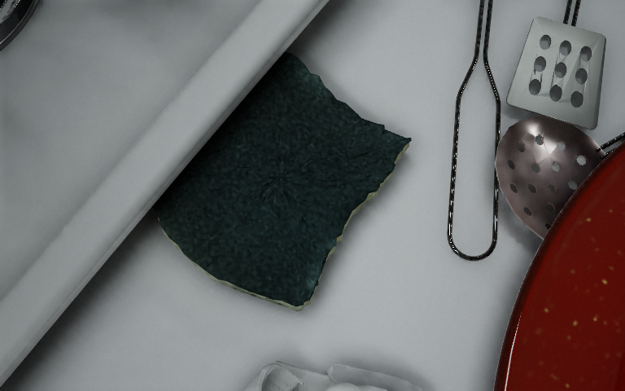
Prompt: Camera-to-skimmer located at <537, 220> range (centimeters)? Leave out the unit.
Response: 18.6

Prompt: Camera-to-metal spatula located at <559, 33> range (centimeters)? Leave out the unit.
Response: 21.1

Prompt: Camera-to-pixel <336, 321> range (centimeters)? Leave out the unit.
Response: 18.8

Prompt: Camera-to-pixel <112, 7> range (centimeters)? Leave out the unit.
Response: 20.4

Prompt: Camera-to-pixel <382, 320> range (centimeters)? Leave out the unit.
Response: 18.9

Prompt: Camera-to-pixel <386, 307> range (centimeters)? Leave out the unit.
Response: 19.0

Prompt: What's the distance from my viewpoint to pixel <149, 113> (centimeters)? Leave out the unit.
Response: 19.5

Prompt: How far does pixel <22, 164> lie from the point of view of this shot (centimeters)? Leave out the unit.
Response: 19.0

